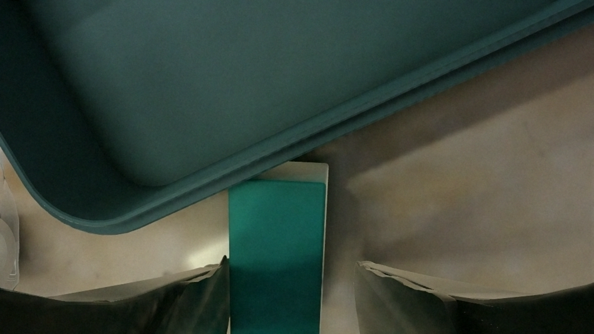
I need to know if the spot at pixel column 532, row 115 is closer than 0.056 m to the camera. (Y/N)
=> N
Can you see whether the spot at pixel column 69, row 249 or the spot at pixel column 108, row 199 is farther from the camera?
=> spot at pixel column 69, row 249
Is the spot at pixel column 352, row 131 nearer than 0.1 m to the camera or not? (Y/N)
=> Y
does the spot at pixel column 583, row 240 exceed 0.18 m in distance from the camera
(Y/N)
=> N
